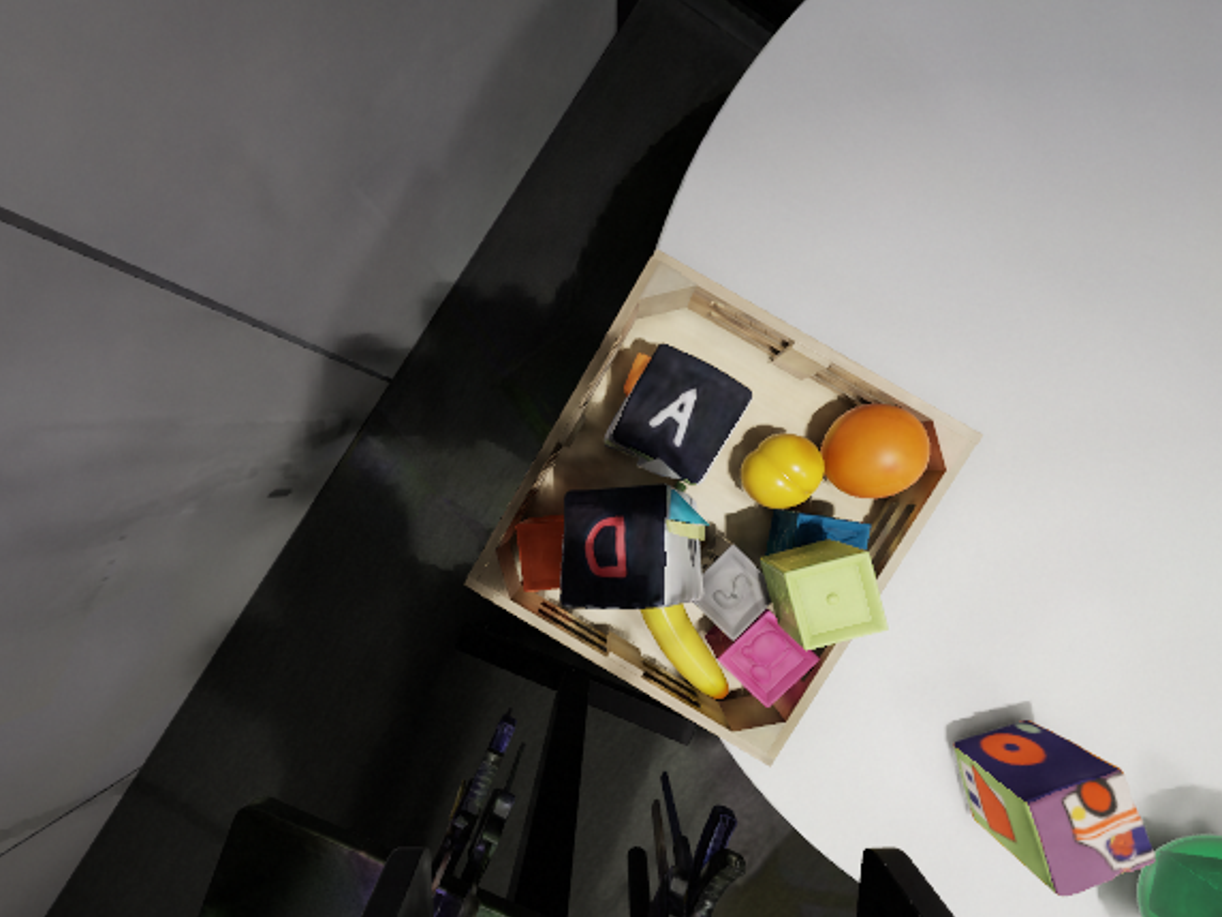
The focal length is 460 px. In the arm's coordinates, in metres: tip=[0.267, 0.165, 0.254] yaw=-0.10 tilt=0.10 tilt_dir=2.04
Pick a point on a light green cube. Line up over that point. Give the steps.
Light green cube: at (825, 612)
Going straight down, the gripper lands at: (621, 603)
Error right in the picture ~ 0.134 m
Error up in the picture ~ -0.009 m
Picture right, in the arm's axes = (cos(yaw), sin(yaw)) = (cos(-0.10), sin(-0.10)) = (0.995, -0.100)
Picture up, in the arm's axes = (-sin(yaw), cos(yaw)) = (0.100, 0.995)
Move = error right * picture right + error up * picture up = 0.134 * (0.995, -0.100) + (-0.009) * (0.100, 0.995) = (0.132, -0.022) m
New position = tip + move = (0.267, 0.165) + (0.132, -0.022) = (0.399, 0.143) m
Distance to move = sqrt(0.132**2 + (-0.022)**2) = 0.134 m
Lined up already (within 0.02 m)? 0.134 >= 0.02, so no
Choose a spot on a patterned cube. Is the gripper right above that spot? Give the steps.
Patterned cube: at (686, 434)
Going straight down, the gripper lands at: (621, 603)
Error right in the picture ~ 0.046 m
Error up in the picture ~ 0.109 m
Picture right, in the arm's axes = (cos(yaw), sin(yaw)) = (cos(-0.10), sin(-0.10)) = (0.995, -0.100)
Picture up, in the arm's axes = (-sin(yaw), cos(yaw)) = (0.100, 0.995)
Move = error right * picture right + error up * picture up = 0.046 * (0.995, -0.100) + 0.109 * (0.100, 0.995) = (0.057, 0.104) m
New position = tip + move = (0.267, 0.165) + (0.057, 0.104) = (0.324, 0.269) m
Distance to move = sqrt(0.057**2 + 0.104**2) = 0.119 m
Lined up (within 0.02 m)? 0.119 >= 0.02, so no
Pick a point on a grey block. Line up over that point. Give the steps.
Grey block: at (731, 578)
Going straight down, the gripper lands at: (621, 603)
Error right in the picture ~ 0.087 m
Error up in the picture ~ 0.002 m
Picture right, in the arm's axes = (cos(yaw), sin(yaw)) = (cos(-0.10), sin(-0.10)) = (0.995, -0.100)
Picture up, in the arm's axes = (-sin(yaw), cos(yaw)) = (0.100, 0.995)
Move = error right * picture right + error up * picture up = 0.087 * (0.995, -0.100) + 0.002 * (0.100, 0.995) = (0.087, -0.007) m
New position = tip + move = (0.267, 0.165) + (0.087, -0.007) = (0.354, 0.158) m
Distance to move = sqrt(0.087**2 + (-0.007)**2) = 0.087 m
Lined up already (within 0.02 m)? 0.087 >= 0.02, so no
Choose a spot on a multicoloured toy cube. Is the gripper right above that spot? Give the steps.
Multicoloured toy cube: at (1060, 832)
Going straight down, the gripper lands at: (621, 603)
Error right in the picture ~ 0.312 m
Error up in the picture ~ -0.171 m
Picture right, in the arm's axes = (cos(yaw), sin(yaw)) = (cos(-0.10), sin(-0.10)) = (0.995, -0.100)
Picture up, in the arm's axes = (-sin(yaw), cos(yaw)) = (0.100, 0.995)
Move = error right * picture right + error up * picture up = 0.312 * (0.995, -0.100) + (-0.171) * (0.100, 0.995) = (0.293, -0.201) m
New position = tip + move = (0.267, 0.165) + (0.293, -0.201) = (0.560, -0.036) m
Distance to move = sqrt(0.293**2 + (-0.201)**2) = 0.355 m
Lined up (within 0.02 m)? 0.355 >= 0.02, so no
